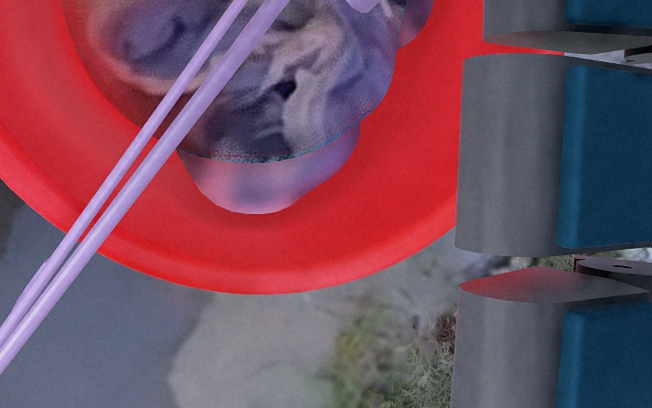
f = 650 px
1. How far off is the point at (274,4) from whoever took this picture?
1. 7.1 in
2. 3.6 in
1.
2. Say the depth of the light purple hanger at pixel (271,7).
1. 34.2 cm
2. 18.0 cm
2.
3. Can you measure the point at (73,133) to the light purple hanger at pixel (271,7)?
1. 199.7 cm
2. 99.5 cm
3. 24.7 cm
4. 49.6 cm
3.
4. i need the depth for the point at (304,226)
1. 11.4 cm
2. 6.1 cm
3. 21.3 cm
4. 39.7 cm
4.
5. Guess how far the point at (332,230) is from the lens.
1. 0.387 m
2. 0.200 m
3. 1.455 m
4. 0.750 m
1.
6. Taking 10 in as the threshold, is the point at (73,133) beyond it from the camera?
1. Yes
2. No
1.
